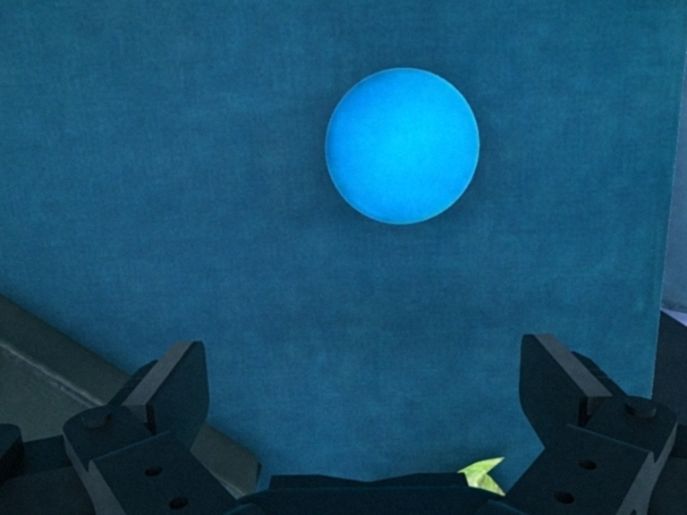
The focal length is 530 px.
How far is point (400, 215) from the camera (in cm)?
21.8
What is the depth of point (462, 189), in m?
0.219
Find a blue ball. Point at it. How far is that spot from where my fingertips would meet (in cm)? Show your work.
Where the fingertips would meet: at (362, 361), depth ≈ 15.1 cm
Blue ball: at (384, 158), depth ≈ 20.1 cm
Ahead = object depth - fingertip depth = 20.1 - 15.1 = 5.0 cm
Right of the fingertips ≈ 1.0 cm
Down from the fingertips ≈ -6.7 cm
Distance = √(ahead² + right² + down²) = √(5.0² + 1.0² + (-6.7)²) = 8.4 cm
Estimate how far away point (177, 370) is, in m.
0.123
